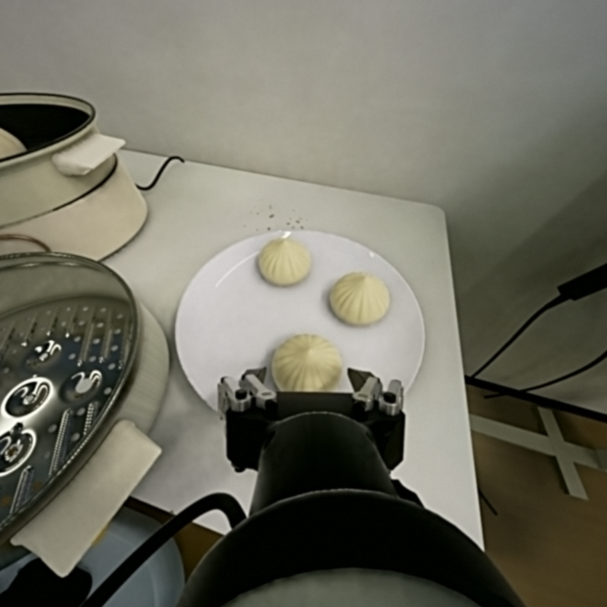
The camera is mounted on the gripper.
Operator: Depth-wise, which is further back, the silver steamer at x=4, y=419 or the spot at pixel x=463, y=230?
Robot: The spot at pixel x=463, y=230.
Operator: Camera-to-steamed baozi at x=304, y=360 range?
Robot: Approx. 212 mm.
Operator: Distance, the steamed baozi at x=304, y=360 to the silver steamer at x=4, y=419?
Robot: Approx. 314 mm.
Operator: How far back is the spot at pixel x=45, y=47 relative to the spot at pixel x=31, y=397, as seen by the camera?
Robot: Approx. 259 mm.
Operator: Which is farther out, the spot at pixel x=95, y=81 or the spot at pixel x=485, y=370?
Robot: The spot at pixel x=485, y=370.
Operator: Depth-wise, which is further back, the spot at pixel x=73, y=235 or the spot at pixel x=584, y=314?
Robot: The spot at pixel x=584, y=314.
